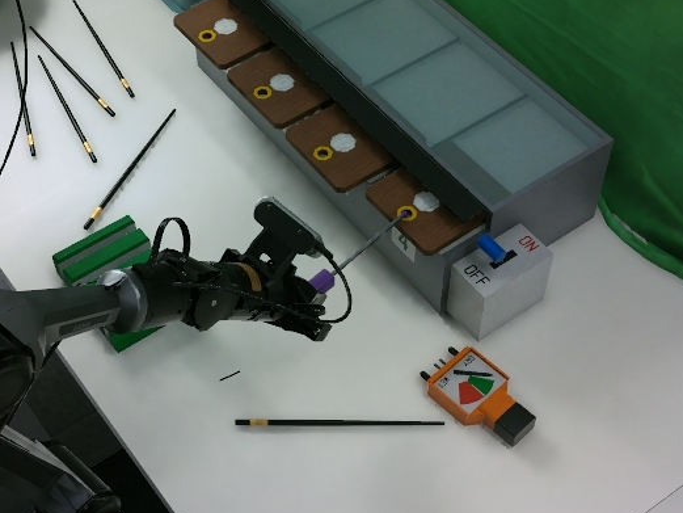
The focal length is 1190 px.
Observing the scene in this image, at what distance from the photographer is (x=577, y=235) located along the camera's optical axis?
1.516m

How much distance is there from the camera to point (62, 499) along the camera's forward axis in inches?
42.64

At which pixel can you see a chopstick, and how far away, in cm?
(346, 421), 134.1 cm

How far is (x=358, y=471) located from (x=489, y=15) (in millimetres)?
656

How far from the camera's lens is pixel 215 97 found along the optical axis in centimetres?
166.9

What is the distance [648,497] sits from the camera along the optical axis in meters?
1.292

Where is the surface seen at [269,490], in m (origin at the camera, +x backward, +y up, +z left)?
(-1.296, -0.254, 0.079)

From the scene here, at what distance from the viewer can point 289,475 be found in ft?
4.288

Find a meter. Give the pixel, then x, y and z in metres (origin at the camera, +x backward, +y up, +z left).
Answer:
[490,402], at (-1.334, -0.163, -0.167)

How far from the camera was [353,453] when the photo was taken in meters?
1.324

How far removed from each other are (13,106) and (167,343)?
0.470 meters

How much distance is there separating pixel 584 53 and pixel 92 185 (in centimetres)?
65.4

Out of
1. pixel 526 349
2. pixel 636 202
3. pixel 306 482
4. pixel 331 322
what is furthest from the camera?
pixel 636 202

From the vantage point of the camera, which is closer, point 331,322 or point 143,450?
point 331,322

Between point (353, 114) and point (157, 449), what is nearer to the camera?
point (157, 449)

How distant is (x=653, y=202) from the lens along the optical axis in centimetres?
148.8

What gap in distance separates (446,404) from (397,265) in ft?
0.670

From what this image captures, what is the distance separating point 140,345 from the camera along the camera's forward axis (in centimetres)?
141.2

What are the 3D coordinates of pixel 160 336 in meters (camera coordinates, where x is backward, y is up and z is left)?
(-1.420, -0.096, 0.216)
